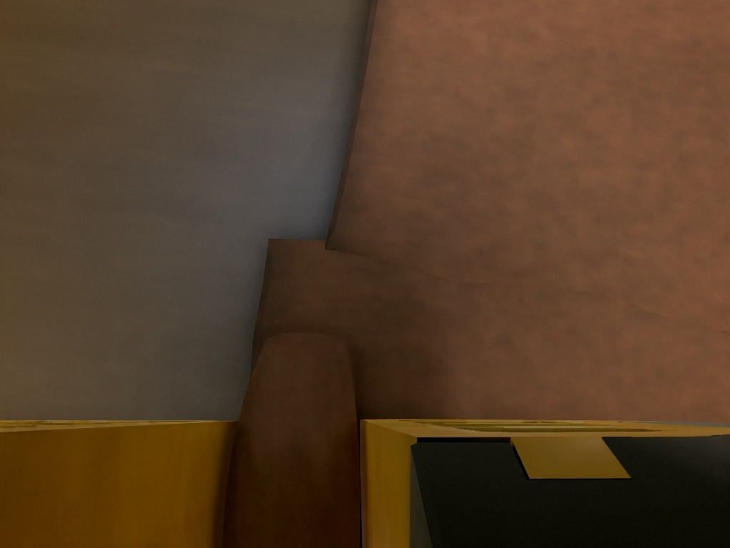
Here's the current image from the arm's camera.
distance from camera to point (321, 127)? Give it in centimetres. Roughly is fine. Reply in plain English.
Maybe 14 centimeters.
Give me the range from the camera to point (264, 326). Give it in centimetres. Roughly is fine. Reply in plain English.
That's 10 centimeters.
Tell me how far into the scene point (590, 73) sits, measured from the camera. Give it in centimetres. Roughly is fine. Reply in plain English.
13 centimeters from the camera.
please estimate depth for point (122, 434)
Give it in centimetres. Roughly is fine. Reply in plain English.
5 centimeters from the camera.
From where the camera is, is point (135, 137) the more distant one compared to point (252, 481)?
Yes
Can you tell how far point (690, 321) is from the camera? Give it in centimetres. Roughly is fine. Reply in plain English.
The depth is 12 centimeters.
